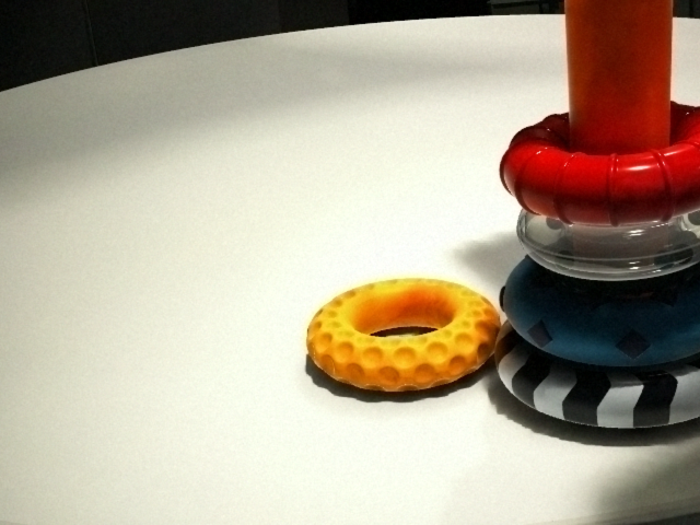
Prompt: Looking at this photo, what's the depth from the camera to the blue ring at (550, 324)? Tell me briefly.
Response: The depth is 476 millimetres.

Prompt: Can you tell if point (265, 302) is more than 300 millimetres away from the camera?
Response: Yes

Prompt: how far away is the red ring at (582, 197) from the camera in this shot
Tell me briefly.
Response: About 444 millimetres.

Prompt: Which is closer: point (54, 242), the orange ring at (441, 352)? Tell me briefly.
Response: The orange ring at (441, 352), it seems.

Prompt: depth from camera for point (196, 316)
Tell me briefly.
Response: It's roughly 623 millimetres from the lens.

